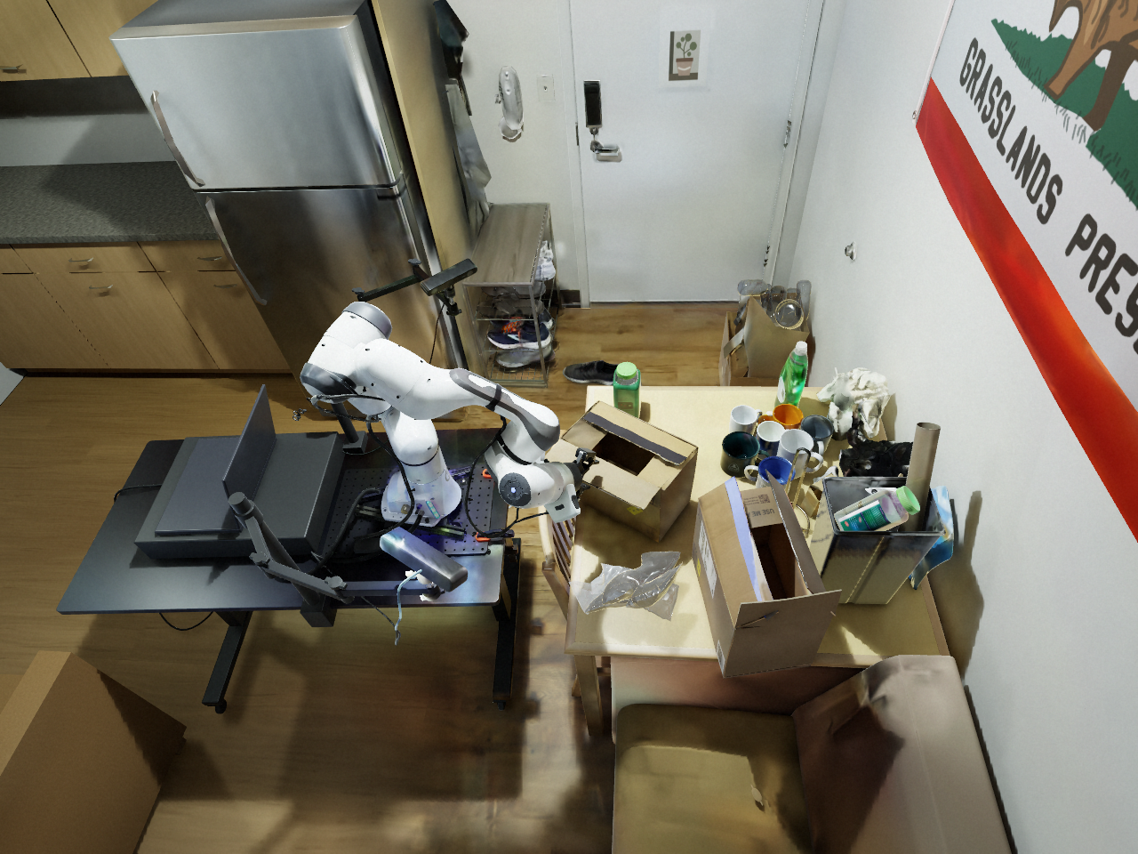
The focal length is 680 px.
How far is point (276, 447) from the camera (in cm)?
202.9
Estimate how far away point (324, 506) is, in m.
1.935
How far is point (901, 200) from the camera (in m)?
1.950
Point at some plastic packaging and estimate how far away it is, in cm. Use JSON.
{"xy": [646, 586], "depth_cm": 159.6}
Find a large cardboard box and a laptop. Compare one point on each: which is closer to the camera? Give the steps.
Large cardboard box: pixel (745, 598), depth ≈ 139.2 cm
Laptop: pixel (189, 504), depth ≈ 188.6 cm
Compare the depths: 139.2 < 188.6
Answer: large cardboard box
